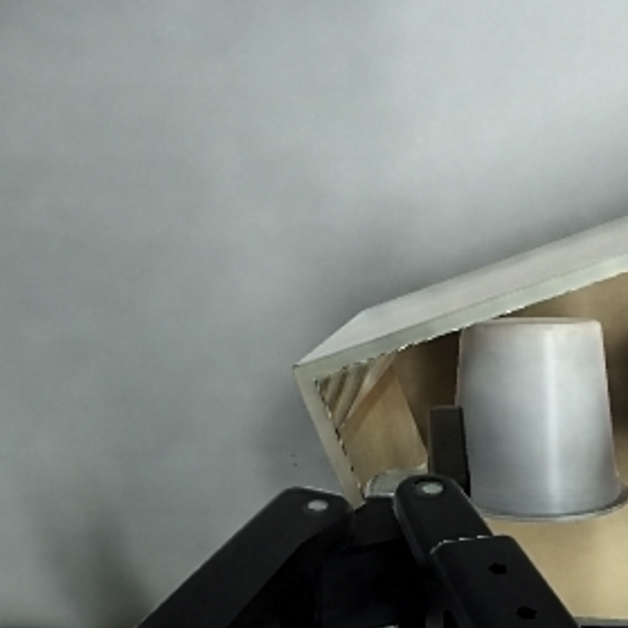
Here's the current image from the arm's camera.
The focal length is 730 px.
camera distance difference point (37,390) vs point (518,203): 6.0 cm
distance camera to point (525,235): 20.0 cm
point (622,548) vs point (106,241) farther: Point (106,241)
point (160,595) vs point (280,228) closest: Point (280,228)
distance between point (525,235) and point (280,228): 7.2 cm
